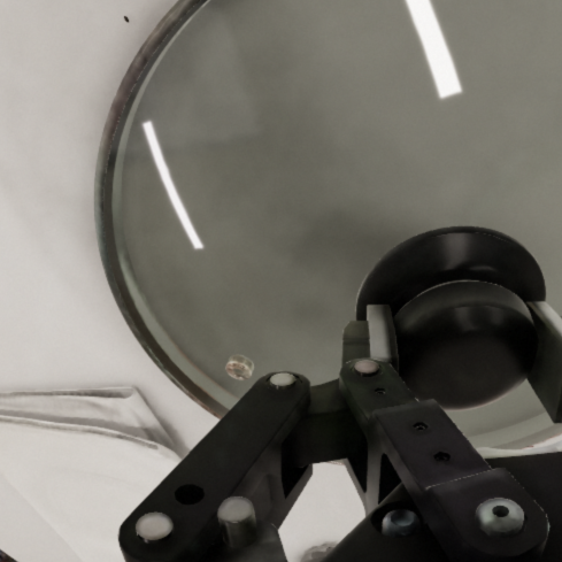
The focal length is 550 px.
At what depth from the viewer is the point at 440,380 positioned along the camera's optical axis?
0.480 ft

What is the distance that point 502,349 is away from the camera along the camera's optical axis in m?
0.14

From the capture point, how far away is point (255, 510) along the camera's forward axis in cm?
9.6

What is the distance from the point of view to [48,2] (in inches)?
6.05

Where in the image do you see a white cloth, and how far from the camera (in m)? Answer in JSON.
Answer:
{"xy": [55, 457], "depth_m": 0.288}

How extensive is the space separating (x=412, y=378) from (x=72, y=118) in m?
0.14

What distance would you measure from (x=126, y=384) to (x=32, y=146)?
0.12 meters

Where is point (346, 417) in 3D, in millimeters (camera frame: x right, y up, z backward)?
(14, -30, -115)

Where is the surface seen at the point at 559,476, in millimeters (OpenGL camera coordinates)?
(46, -35, -81)

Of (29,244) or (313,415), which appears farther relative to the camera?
(29,244)

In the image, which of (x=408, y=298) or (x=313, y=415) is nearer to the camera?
(x=313, y=415)

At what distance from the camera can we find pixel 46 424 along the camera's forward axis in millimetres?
271

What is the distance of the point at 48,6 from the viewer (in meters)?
0.15

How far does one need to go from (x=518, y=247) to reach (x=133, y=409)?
0.631 ft

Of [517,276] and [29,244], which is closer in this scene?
[517,276]

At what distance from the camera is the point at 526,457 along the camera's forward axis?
0.09 meters

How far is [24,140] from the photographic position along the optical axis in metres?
0.19

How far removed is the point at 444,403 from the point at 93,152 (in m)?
0.14
